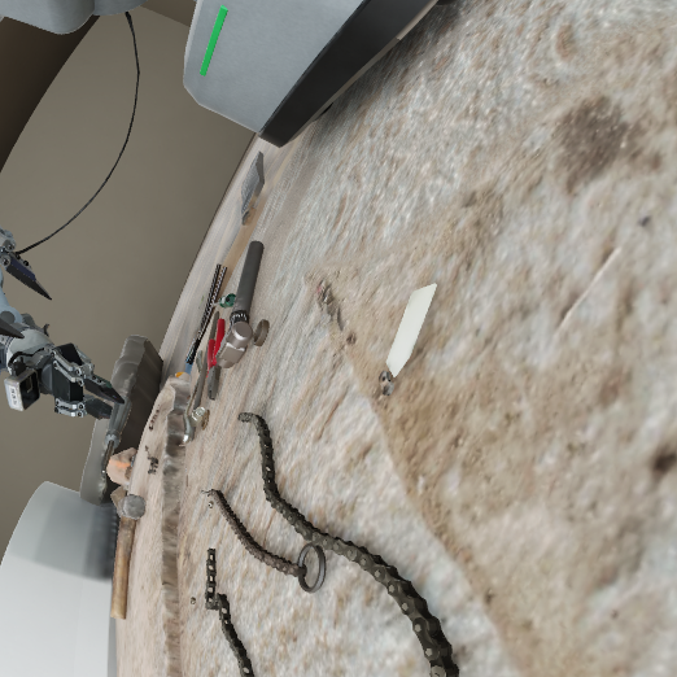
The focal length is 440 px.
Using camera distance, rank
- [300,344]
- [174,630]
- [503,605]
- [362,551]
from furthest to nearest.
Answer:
[174,630] → [300,344] → [362,551] → [503,605]

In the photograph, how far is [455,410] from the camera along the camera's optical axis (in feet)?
0.67

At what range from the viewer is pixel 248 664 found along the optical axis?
273 mm

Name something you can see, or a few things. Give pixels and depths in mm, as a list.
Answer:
- dark metal bicycle chain [403, 593]: 166 mm
- sledge hammer [132, 510]: 706 mm

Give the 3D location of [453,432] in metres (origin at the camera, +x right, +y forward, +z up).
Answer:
(0.054, 0.200, -0.045)

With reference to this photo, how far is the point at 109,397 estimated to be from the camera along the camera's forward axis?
456 mm

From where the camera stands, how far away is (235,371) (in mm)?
595

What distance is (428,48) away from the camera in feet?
1.35

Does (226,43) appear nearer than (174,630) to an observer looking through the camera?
Yes

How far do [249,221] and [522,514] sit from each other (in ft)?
4.31

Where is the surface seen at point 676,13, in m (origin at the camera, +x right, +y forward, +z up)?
(0.173, 0.135, 0.170)

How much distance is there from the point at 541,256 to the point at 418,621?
16.8cm

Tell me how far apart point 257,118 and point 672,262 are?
0.60 m

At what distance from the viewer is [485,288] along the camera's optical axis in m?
0.21

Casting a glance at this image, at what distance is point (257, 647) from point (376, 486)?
0.19m

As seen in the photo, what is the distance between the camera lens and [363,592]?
199mm

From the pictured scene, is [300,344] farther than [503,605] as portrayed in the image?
Yes

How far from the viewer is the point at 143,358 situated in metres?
1.71
